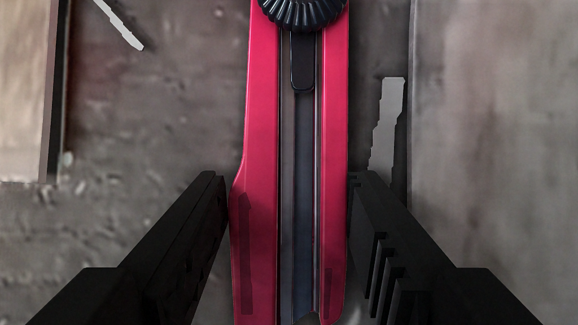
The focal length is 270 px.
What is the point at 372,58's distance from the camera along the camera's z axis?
0.08 metres

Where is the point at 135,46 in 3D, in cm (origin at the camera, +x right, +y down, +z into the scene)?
(-4.4, -3.3, 7.5)

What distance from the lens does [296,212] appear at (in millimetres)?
72

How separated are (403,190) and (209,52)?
2.80 inches

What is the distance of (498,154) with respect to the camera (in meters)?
0.07

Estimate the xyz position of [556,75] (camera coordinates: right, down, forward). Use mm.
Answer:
(75, -24, 74)

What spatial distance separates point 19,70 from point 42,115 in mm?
14

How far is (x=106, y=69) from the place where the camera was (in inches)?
3.10

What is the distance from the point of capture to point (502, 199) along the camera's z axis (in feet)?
0.24

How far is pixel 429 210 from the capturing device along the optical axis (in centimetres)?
7.4

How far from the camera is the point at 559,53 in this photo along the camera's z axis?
74 mm

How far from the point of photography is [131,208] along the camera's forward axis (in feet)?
0.26

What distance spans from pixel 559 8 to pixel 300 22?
0.243 ft

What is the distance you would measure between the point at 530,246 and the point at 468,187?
2.4 cm
